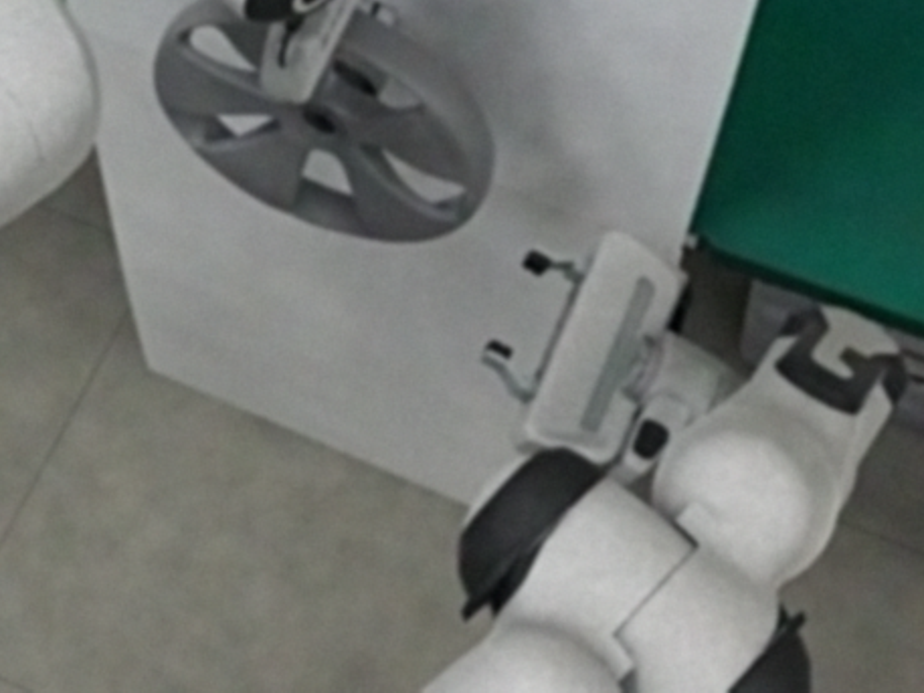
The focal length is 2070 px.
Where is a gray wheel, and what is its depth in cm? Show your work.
Position in the image: (449, 128)
Opposite edges: (164, 32), (486, 193)
Span in the image = sqrt((486 - 164)**2 + (193 - 32)**2) = 360 px
True span ~ 28.7 cm
Depth = focal length * true span / span in the image = 2070 * 28.7 / 360 = 165.0 cm
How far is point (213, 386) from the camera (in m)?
2.639
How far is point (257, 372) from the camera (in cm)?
252.0
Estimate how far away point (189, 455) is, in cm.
263.1
